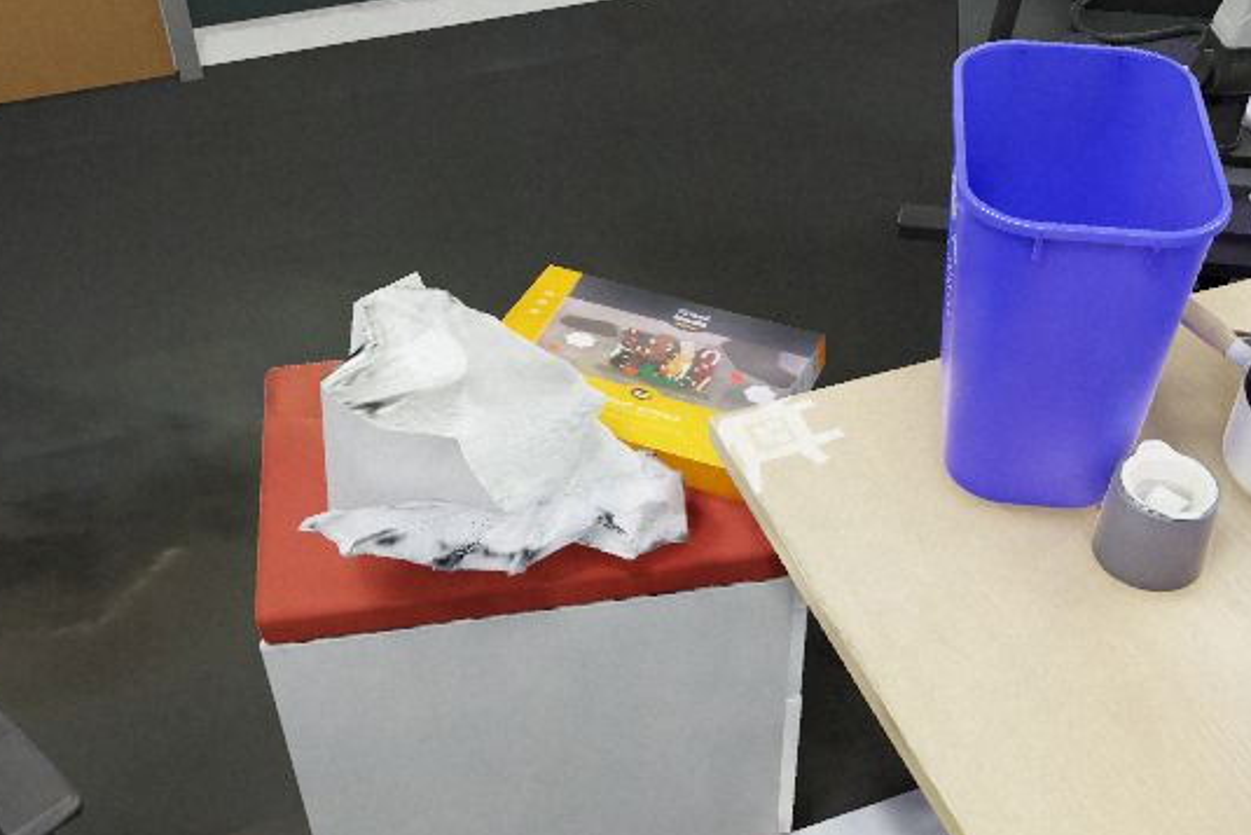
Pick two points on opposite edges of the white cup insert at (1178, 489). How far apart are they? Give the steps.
Physical size ≈ 7.4 cm
Edges: (1127, 460), (1208, 507)
Size in the image = √((1208 - 1127)² + (507 - 460)²) = 94 px
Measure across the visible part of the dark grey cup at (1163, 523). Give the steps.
Physical size ≈ 9.0 cm
Edges: (1101, 508), (1213, 536)
Size in the image = √((1213 - 1101)² + (536 - 508)²) = 115 px
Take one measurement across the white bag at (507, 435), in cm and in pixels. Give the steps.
Physical size ≈ 21.9 cm
Edges: (487, 570), (523, 339)
Size in the image = √((523 - 487)² + (570 - 339)²) = 234 px
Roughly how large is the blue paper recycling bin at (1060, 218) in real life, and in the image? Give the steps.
Physical size ≈ 40.3 cm
Edges: (1076, 509), (1096, 44)
Size in the image = √((1096 - 1076)² + (509 - 44)²) = 465 px
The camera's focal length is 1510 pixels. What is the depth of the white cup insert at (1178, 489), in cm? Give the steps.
Distance from the camera = focal length · physical size / size in the image = 1510 · 7.4 / 94 = 118.9 cm
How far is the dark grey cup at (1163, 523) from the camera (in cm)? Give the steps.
Distance from the camera = focal length · physical size / size in the image = 1510 · 9.0 / 115 = 118.2 cm
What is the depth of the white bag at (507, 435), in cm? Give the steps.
Distance from the camera = focal length · physical size / size in the image = 1510 · 21.9 / 234 = 141.3 cm
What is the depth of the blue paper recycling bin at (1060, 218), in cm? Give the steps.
Distance from the camera = focal length · physical size / size in the image = 1510 · 40.3 / 465 = 130.9 cm
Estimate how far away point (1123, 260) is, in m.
1.117
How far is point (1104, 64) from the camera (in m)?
1.310
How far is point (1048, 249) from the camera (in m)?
1.116
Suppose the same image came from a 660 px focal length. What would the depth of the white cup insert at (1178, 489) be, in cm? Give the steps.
Distance from the camera = focal length · physical size / size in the image = 660 · 7.4 / 94 = 52.0 cm
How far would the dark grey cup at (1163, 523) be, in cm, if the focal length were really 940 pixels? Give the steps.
Distance from the camera = focal length · physical size / size in the image = 940 · 9.0 / 115 = 73.6 cm
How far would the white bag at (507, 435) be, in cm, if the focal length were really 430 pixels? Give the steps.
Distance from the camera = focal length · physical size / size in the image = 430 · 21.9 / 234 = 40.2 cm
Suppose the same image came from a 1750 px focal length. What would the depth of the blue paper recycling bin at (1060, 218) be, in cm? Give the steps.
Distance from the camera = focal length · physical size / size in the image = 1750 · 40.3 / 465 = 151.7 cm
